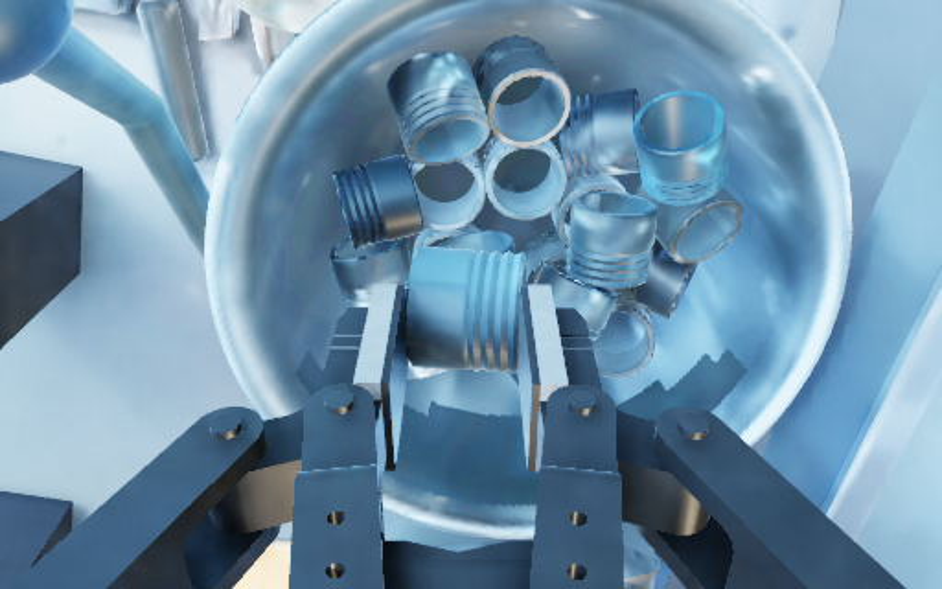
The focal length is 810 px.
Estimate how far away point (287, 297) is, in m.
0.280
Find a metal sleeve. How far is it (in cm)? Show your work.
Location: (455, 288)
Opposite edges: (460, 369), (468, 248)
Apparent size = sqrt((468 - 460)^2 + (369 - 248)^2) = 121 px
True size: about 2.8 cm
Distance = focal length * true size / apparent size = 810 * 2.8 / 121 = 18.7 cm
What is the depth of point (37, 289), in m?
0.894
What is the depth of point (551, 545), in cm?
10.8
